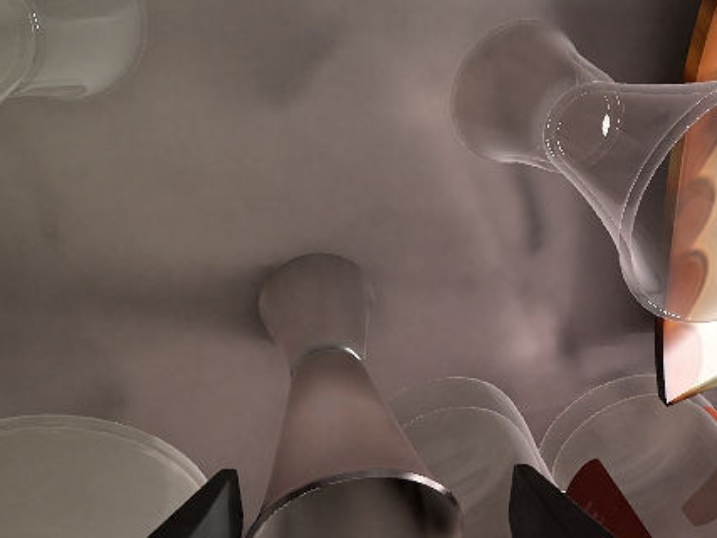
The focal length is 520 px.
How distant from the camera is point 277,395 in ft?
0.64

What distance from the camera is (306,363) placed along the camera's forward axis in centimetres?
13.5

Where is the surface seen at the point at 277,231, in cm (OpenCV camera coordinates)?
(-2.5, -1.2, 16.2)

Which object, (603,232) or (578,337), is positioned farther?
(578,337)

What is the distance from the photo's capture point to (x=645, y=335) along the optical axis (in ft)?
0.69

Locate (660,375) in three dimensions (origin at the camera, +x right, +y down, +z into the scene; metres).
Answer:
(0.111, 0.039, 0.188)

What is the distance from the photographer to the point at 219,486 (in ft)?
0.30

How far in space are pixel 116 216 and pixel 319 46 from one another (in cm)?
7.5

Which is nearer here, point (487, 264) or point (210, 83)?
point (210, 83)

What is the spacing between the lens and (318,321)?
0.15 metres

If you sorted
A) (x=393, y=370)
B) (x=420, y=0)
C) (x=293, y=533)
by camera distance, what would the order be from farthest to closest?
(x=393, y=370), (x=420, y=0), (x=293, y=533)

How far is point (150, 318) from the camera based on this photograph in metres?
0.17

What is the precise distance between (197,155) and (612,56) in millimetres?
124

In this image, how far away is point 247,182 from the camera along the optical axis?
0.15 meters

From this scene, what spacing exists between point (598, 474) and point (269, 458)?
0.13 metres

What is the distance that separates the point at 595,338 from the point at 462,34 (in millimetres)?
130

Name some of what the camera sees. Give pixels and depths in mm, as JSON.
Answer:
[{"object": "steel jigger", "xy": [355, 490], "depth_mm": 128}]

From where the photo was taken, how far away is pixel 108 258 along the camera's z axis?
0.517ft
